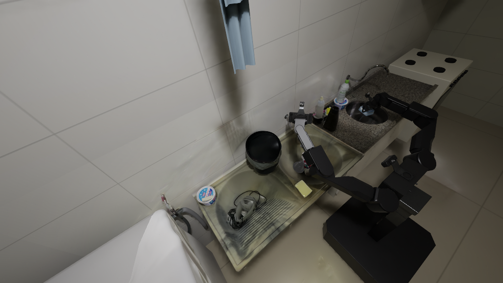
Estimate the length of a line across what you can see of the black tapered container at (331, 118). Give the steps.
Physical size: about 20.5 cm
Edge pixels: (328, 130), (336, 106)
Apparent size = sqrt((336 - 328)^2 + (130 - 106)^2) = 25 px
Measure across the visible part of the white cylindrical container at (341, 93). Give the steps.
Physical size: about 18.3 cm
Edge pixels: (338, 103), (346, 83)
Apparent size = sqrt((346 - 338)^2 + (103 - 83)^2) = 22 px
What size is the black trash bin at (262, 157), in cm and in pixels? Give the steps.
Physical size: about 31.1 cm
Edge pixels: (263, 130), (263, 174)
Apparent size = 174 - 130 = 44 px
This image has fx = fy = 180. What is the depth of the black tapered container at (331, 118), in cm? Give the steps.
Depth = focal length * physical size / apparent size = 180 * 20.5 / 25 = 147.6 cm
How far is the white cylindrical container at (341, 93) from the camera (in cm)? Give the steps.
Depth = focal length * physical size / apparent size = 180 * 18.3 / 22 = 149.7 cm
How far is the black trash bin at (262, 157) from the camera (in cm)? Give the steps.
Depth = focal length * physical size / apparent size = 180 * 31.1 / 44 = 127.2 cm
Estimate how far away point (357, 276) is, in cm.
150.8
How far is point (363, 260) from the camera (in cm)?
138.1
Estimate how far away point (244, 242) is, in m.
1.070
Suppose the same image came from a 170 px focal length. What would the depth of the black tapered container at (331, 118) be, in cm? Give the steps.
Depth = focal length * physical size / apparent size = 170 * 20.5 / 25 = 139.4 cm
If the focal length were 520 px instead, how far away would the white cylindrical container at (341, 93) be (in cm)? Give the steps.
Depth = focal length * physical size / apparent size = 520 * 18.3 / 22 = 432.5 cm
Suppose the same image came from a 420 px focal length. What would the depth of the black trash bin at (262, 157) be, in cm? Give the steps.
Depth = focal length * physical size / apparent size = 420 * 31.1 / 44 = 296.9 cm
